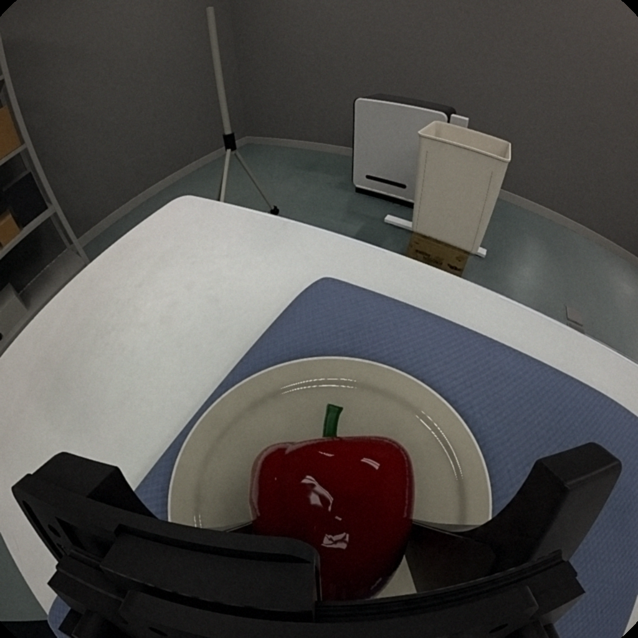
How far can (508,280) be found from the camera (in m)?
1.386

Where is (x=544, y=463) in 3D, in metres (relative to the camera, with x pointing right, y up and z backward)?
(0.043, -0.027, -0.042)

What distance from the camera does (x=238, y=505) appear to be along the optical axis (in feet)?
0.503

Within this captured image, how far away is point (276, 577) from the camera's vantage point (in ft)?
0.090

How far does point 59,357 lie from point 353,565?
1.317ft

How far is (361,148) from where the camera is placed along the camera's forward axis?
1.679 metres

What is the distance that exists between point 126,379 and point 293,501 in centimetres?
25.7

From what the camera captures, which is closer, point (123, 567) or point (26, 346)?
point (123, 567)

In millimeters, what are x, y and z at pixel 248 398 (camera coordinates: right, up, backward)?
(-46, -52, -191)

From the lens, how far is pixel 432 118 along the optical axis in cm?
131.4

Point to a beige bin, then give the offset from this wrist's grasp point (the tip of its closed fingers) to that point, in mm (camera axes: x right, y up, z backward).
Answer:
(463, 195), offset (537, 570, -851)

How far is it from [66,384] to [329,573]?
34.8cm

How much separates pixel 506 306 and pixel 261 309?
0.945ft

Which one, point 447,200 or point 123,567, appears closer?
point 123,567

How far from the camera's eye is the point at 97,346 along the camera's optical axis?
29.7 cm

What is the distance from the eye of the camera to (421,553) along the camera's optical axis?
9.3 cm

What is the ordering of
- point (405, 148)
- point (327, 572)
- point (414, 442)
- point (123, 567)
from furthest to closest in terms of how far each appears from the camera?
point (405, 148)
point (414, 442)
point (327, 572)
point (123, 567)

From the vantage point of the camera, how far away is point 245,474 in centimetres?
16.6
